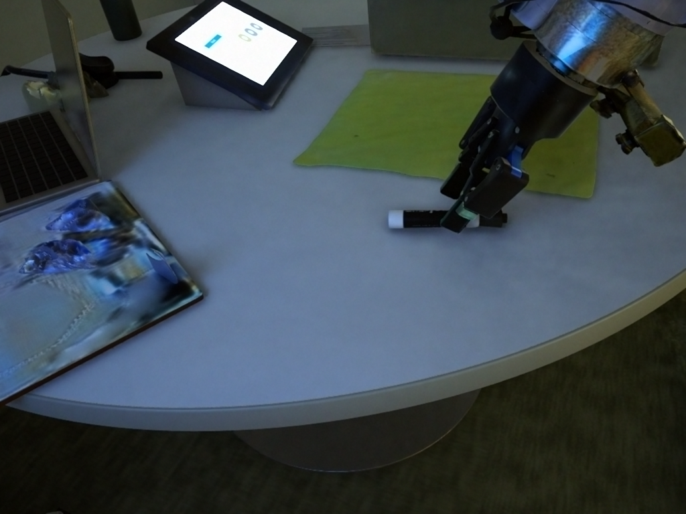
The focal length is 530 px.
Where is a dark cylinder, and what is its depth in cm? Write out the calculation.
Location: (131, 29)
Edge pixels: (107, 22), (135, 13)
Apparent size = √((135 - 107)² + (22 - 13)²) = 29 px
Physical size ≈ 6.5 cm
Distance from the camera = focal length · physical size / apparent size = 530 · 6.5 / 29 = 118.8 cm
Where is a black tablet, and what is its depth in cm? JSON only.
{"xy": [242, 39], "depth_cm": 92.1}
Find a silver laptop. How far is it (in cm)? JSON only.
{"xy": [29, 154], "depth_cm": 76.9}
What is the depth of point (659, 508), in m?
0.99
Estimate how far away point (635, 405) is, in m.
1.16
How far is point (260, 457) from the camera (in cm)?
116.6
